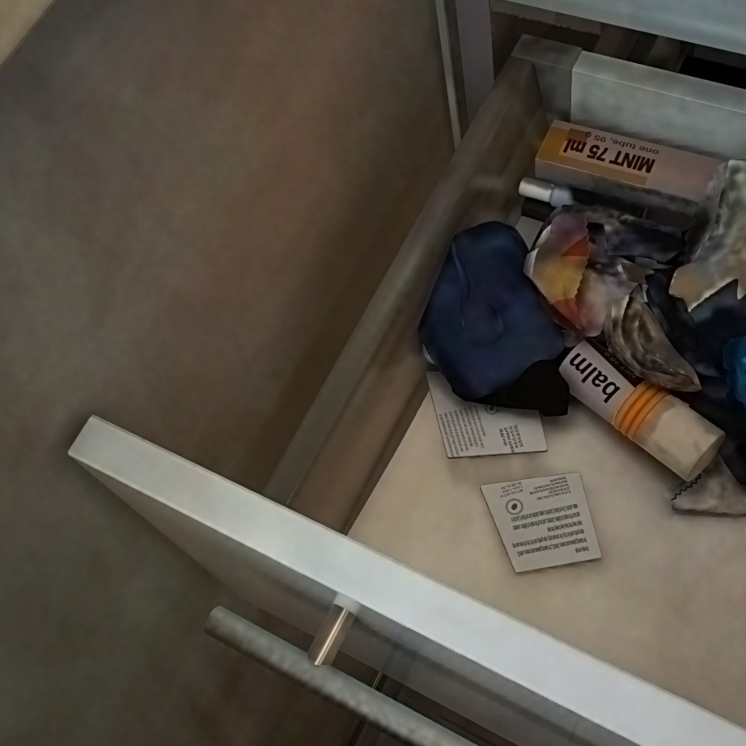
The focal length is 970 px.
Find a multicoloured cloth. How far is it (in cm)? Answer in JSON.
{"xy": [580, 292], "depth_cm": 53.0}
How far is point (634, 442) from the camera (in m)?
0.53
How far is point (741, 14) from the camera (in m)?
0.48
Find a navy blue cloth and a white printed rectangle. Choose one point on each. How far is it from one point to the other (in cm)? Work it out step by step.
Navy blue cloth: at (483, 274), depth: about 54.0 cm
White printed rectangle: at (561, 534), depth: about 50.7 cm
Gap in the image plane: about 14.3 cm
Depth gap = 54.0 - 50.7 = 3.3 cm
Total distance = sqrt(gap in the image plane^2 + depth gap^2) = sqrt(14.3^2 + 3.3^2) = 14.7 cm
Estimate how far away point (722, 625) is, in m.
0.47
